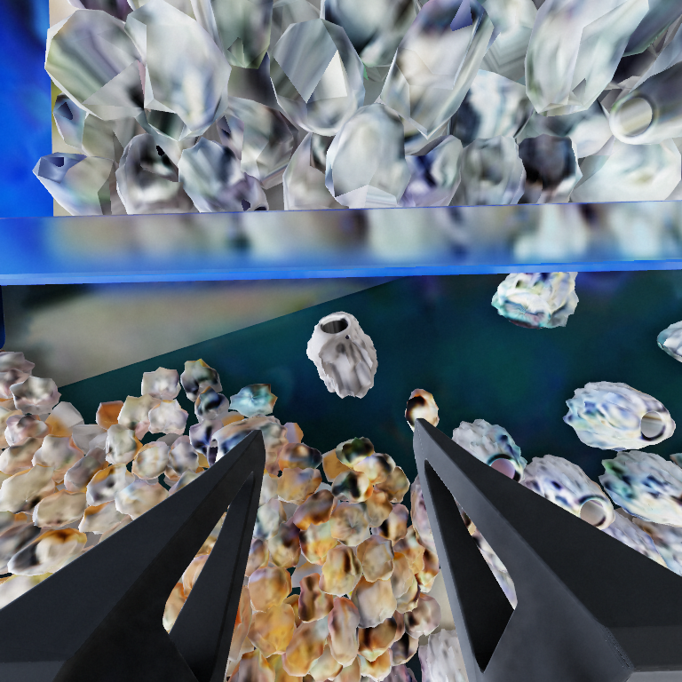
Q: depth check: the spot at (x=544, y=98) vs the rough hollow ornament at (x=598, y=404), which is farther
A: the rough hollow ornament at (x=598, y=404)
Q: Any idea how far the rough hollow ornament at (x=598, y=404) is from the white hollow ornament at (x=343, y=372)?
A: approximately 151 mm
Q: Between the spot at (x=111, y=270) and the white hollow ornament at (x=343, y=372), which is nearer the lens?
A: the spot at (x=111, y=270)
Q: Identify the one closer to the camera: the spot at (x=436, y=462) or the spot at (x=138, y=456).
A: the spot at (x=436, y=462)
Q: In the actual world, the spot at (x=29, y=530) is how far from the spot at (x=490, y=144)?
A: approximately 281 mm
